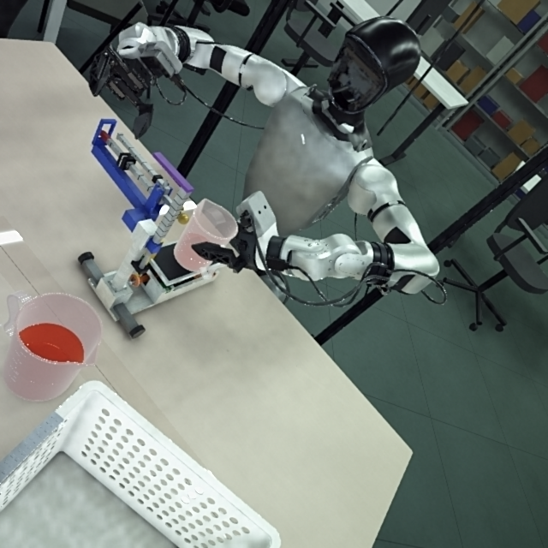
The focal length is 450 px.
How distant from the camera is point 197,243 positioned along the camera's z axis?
0.693 meters

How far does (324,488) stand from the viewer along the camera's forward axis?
722mm

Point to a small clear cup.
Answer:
[217, 227]

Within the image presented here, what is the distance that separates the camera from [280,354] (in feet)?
2.767

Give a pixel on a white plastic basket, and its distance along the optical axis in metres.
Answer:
[52, 497], 0.508 metres

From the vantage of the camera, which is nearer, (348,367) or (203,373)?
(203,373)

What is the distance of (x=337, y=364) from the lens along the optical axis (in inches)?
82.64

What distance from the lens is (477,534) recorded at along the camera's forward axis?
194.5cm

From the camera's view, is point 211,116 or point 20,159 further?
point 211,116

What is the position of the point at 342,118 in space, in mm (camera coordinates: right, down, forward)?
(123, -282, 813)

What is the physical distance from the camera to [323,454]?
76.1 cm

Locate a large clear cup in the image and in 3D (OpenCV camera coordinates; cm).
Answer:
(45,351), at (-28.2, 9.6, 55.4)

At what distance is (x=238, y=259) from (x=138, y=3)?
162.7 centimetres

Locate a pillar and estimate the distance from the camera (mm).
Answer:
[122, 276], 661 mm

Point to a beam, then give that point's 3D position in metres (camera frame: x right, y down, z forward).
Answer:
[159, 177], at (-0.156, -0.132, 0.614)

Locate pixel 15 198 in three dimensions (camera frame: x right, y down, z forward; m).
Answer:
(-0.417, -0.122, 0.724)

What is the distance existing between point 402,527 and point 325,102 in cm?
164.6

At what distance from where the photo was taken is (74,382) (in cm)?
60.3

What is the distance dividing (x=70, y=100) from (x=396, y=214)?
0.712 meters

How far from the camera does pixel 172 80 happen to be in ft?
2.341

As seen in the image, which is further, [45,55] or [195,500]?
[45,55]

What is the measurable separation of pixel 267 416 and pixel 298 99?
1.872 feet
